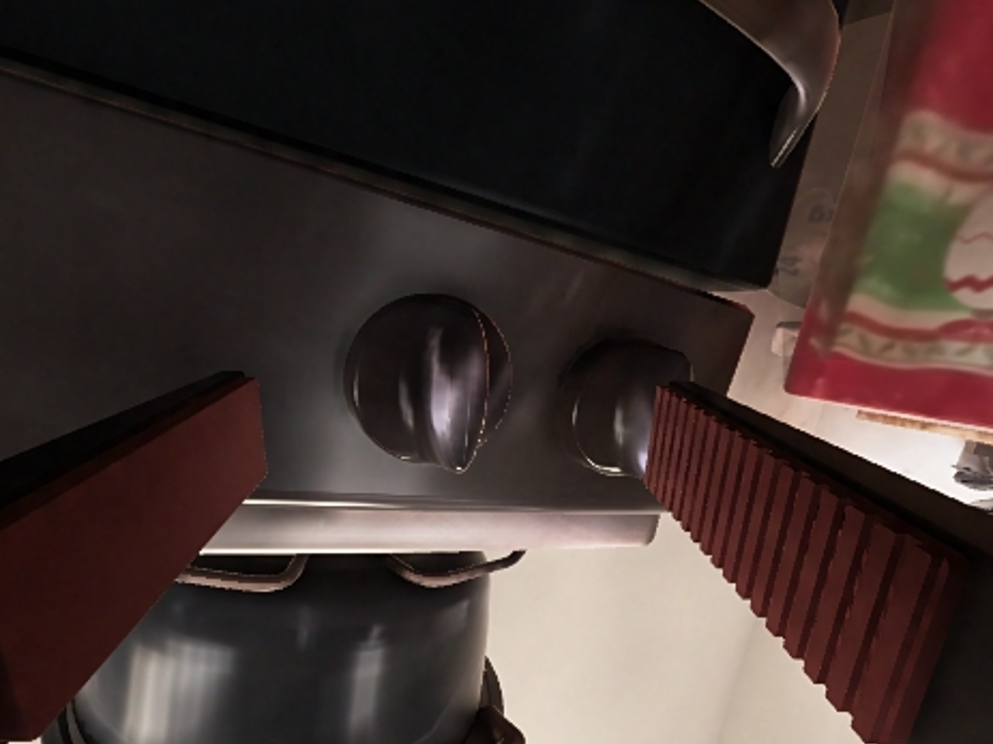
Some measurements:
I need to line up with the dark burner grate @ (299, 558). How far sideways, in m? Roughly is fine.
Left by 0.07m.
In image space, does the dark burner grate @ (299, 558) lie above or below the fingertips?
Below.
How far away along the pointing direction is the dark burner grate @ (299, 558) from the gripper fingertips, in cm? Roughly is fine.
9cm.
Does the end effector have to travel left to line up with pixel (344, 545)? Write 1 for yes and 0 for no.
1
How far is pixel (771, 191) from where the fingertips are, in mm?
147mm.
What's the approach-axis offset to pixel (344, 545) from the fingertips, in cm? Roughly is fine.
4cm.
